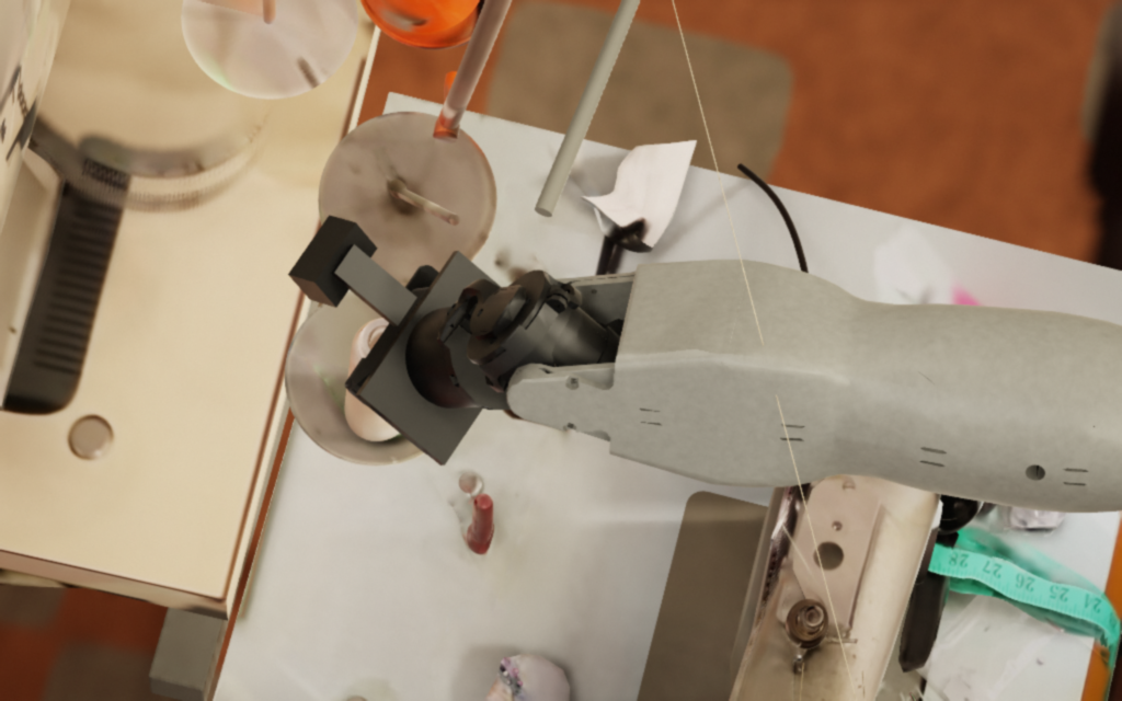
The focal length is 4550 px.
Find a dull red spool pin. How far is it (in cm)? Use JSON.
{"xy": [478, 529], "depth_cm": 283.7}
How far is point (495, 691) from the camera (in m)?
2.788
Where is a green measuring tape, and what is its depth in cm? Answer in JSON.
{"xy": [993, 579], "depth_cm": 283.5}
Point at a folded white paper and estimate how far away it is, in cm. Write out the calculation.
Position in the image: (627, 227)
Opposite edges: (604, 234), (692, 155)
Span in pixels = √((692 - 604)² + (234 - 155)²) = 118 px
Actual span ≈ 7.8 cm
Distance = focal length · actual span / span in pixels = 4550 · 7.8 / 118 = 300.8 cm
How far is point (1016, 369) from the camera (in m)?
2.371
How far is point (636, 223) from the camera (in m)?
2.918
